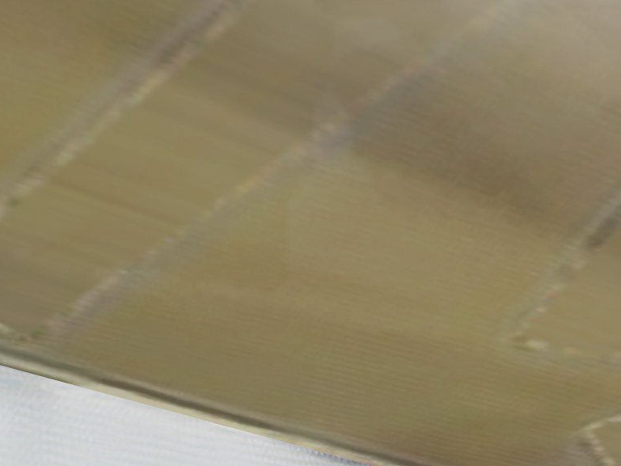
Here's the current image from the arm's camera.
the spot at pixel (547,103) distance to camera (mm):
161
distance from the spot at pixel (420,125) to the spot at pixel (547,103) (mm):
22
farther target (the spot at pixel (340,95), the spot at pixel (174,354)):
spot at pixel (174,354)
